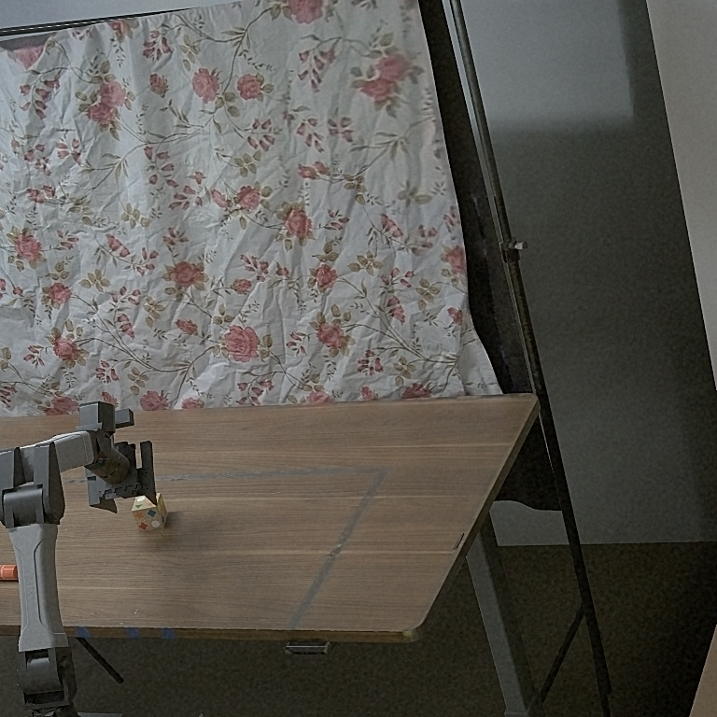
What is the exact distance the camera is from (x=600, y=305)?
14.336 ft

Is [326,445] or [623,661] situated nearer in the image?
[326,445]

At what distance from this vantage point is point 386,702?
432.4 centimetres

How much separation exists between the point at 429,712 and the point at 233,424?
0.897 meters

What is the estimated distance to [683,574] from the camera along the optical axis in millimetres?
4477

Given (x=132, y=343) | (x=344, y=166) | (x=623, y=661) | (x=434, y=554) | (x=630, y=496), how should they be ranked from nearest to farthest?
(x=434, y=554) → (x=344, y=166) → (x=132, y=343) → (x=623, y=661) → (x=630, y=496)

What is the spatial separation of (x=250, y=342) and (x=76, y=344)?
387 millimetres

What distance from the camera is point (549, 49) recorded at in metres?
4.117

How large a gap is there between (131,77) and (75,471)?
807 millimetres

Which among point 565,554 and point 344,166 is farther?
point 565,554

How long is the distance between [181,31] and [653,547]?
187.0 cm

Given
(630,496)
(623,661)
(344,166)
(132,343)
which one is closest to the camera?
(344,166)

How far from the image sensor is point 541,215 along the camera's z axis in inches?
169.75

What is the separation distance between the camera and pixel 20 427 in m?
4.051

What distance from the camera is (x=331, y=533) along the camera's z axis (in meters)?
3.341

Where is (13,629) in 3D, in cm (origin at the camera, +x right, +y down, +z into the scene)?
(-61.1, 48.0, 334.2)

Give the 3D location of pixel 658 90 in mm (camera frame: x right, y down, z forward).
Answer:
(649, -580, 4078)

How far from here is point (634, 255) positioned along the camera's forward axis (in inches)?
168.54

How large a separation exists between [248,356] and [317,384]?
0.151m

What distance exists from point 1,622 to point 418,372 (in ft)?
3.081

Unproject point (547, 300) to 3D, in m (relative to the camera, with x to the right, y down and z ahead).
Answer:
(0.442, -0.136, 4.409)

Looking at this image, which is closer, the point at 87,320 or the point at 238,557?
the point at 238,557

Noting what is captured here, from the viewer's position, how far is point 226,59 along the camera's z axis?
3.488 m
